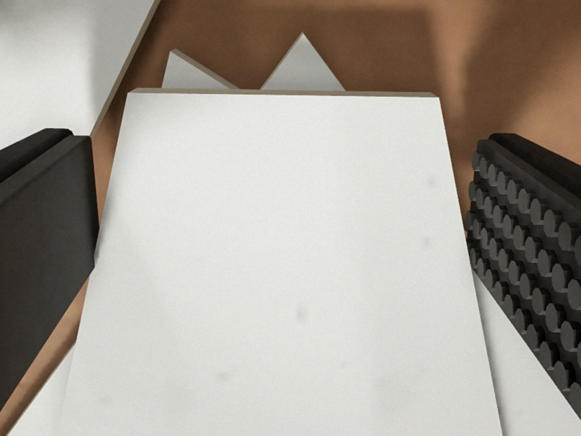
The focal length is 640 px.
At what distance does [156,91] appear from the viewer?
0.094 meters

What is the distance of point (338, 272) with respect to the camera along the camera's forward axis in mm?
101

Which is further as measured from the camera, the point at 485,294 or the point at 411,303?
the point at 485,294

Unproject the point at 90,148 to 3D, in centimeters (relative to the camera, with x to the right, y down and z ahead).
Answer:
(-3.0, -1.0, 9.8)

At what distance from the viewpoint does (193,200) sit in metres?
0.097

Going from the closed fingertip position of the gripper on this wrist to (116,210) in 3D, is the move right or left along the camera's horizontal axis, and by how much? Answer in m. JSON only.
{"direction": "left", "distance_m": 0.025}

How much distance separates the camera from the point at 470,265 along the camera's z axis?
100 millimetres

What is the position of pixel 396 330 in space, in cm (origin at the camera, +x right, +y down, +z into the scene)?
(1.7, 1.8, 10.4)

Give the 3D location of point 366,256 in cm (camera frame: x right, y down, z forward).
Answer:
(1.2, 0.6, 10.0)

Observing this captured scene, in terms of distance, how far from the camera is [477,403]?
0.108m

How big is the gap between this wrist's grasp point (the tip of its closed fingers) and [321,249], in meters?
0.014

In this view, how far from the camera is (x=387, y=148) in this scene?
95 mm

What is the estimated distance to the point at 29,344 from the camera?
7.4 centimetres

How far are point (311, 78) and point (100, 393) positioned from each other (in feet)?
0.208

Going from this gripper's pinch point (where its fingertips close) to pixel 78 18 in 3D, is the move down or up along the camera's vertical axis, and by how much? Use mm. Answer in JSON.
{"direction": "up", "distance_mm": 29}

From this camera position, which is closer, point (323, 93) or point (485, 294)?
point (323, 93)

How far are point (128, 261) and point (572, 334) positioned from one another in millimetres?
65

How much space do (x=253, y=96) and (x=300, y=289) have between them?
31 mm

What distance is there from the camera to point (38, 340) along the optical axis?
0.077m

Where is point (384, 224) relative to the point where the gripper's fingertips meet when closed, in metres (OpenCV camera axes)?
(0.016, 0.006, -0.010)

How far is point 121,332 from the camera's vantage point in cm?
10.4

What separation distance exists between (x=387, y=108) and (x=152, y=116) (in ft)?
0.111

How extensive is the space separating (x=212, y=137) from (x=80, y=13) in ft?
0.124

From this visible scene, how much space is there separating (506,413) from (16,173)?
105 millimetres
